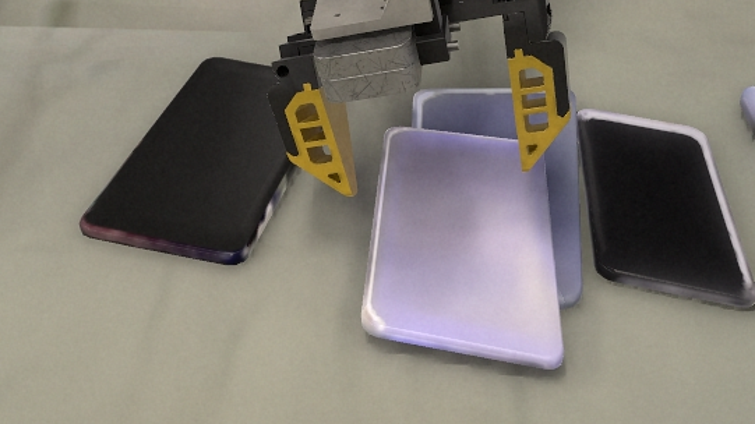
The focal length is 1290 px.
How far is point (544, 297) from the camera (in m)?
0.61
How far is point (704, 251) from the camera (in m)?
0.65
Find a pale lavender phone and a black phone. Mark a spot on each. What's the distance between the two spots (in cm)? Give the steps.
Pale lavender phone: at (454, 276), depth ≈ 62.7 cm
Black phone: at (632, 170), depth ≈ 69.7 cm
Offset in the image plane ≈ 11.8 cm
Depth offset = 69.7 − 62.7 = 7.0 cm
Total distance = √(offset in the image plane² + depth offset²) = √(11.8² + 7.0²) = 13.7 cm
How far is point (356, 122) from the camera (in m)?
0.76
